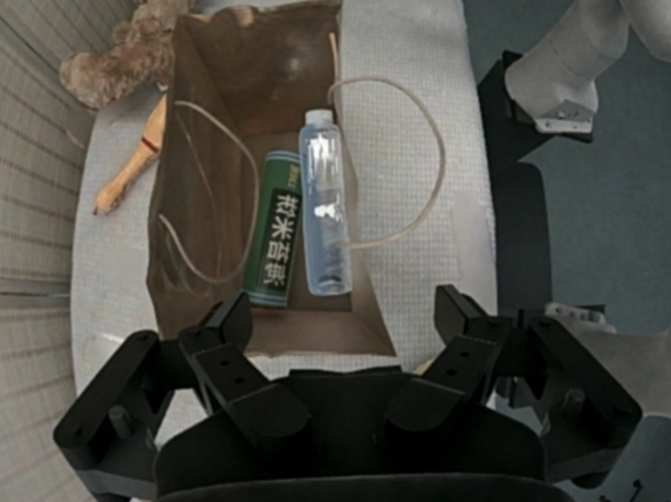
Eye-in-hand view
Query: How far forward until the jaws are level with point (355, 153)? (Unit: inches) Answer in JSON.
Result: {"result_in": 14.6}
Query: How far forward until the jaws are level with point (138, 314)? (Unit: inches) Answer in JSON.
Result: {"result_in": 10.4}
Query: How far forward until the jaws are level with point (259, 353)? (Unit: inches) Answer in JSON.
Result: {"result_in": 1.0}
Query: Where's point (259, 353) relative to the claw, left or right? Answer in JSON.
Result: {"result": "left"}
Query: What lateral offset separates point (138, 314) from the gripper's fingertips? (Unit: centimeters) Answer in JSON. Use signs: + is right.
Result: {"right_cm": -31.7}
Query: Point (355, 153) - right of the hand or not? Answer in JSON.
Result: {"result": true}
